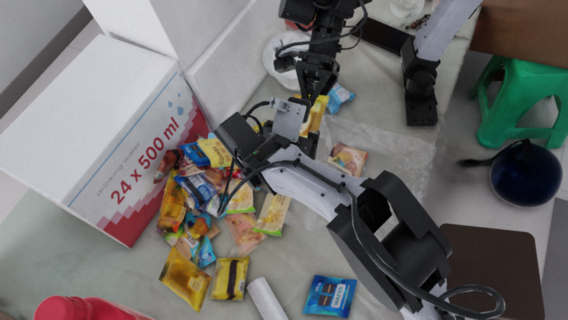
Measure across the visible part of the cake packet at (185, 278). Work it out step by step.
Physical span ≈ 6.4 cm
Opposite edges: (175, 292), (196, 266)
Span in the image = √((196 − 175)² + (292 − 266)²) = 33 px
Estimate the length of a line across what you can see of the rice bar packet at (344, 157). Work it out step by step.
Physical span ≈ 8.1 cm
Opposite edges: (330, 152), (363, 165)
Span in the image = √((363 − 330)² + (165 − 152)²) = 35 px
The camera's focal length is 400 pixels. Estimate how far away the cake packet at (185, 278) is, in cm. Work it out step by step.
Distance = focal length × physical span ÷ span in the image = 400 × 6.4 ÷ 33 = 77.6 cm
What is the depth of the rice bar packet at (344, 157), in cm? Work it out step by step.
Distance = focal length × physical span ÷ span in the image = 400 × 8.1 ÷ 35 = 92.6 cm
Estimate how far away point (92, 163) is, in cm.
69.9
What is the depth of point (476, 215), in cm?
134.4
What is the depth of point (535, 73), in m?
1.173
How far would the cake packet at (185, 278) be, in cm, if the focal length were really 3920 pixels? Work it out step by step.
Distance = focal length × physical span ÷ span in the image = 3920 × 6.4 ÷ 33 = 760.2 cm
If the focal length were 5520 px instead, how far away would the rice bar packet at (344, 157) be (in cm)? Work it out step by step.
Distance = focal length × physical span ÷ span in the image = 5520 × 8.1 ÷ 35 = 1277.5 cm
